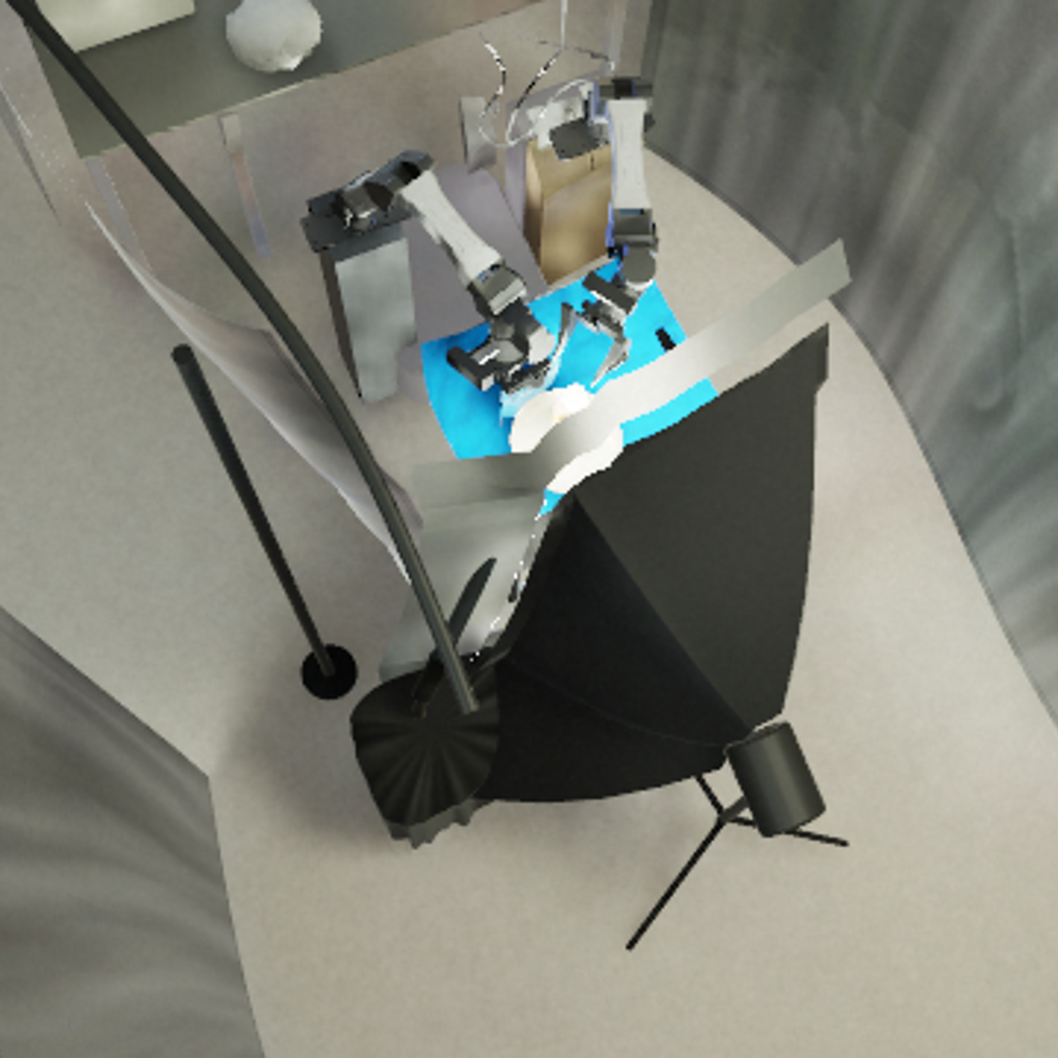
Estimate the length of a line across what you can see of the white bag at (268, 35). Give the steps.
Real size ≈ 17.6 cm
Edges: (227, 35), (320, 35)
Apparent size = 320 − 227 = 93 px
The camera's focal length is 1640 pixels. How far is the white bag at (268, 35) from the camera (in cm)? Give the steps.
Distance = focal length × real size ÷ apparent size = 1640 × 17.6 ÷ 93 = 310.4 cm
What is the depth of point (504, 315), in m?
2.66
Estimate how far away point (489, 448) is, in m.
2.93
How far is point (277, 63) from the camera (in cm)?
313.2
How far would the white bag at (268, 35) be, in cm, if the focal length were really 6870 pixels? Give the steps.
Distance = focal length × real size ÷ apparent size = 6870 × 17.6 ÷ 93 = 1300.1 cm
